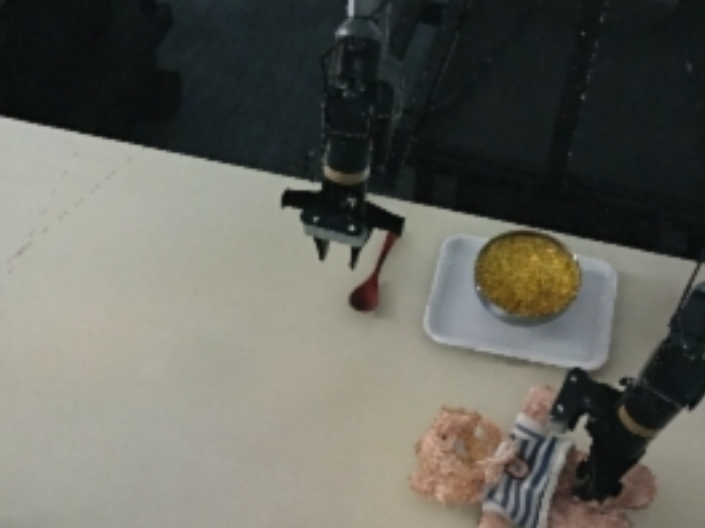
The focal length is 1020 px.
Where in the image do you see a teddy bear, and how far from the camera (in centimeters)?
(516, 489), 121.6 centimeters

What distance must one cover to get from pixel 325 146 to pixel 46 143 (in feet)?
2.000

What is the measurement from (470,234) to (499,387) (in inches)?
10.48

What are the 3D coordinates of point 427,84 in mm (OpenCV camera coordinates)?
(125, -296, 1709)

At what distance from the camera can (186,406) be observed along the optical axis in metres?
1.379

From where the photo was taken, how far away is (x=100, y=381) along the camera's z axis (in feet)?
4.604

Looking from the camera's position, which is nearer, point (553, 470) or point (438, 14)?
point (553, 470)

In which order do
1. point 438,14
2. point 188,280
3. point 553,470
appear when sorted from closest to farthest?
point 553,470 < point 188,280 < point 438,14

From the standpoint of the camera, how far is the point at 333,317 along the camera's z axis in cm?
146.1

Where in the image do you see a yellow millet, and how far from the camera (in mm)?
[529, 296], 1404 mm

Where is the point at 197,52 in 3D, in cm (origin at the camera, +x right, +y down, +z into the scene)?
(-42.8, -58.3, 288.7)

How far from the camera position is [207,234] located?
1.553 m

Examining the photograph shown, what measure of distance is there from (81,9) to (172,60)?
1.563 feet

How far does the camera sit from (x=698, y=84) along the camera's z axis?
173.5 cm

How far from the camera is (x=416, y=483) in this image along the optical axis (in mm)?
1260

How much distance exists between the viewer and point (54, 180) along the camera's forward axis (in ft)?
5.312

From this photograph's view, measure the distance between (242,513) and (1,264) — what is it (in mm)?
545

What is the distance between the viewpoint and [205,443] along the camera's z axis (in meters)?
1.345
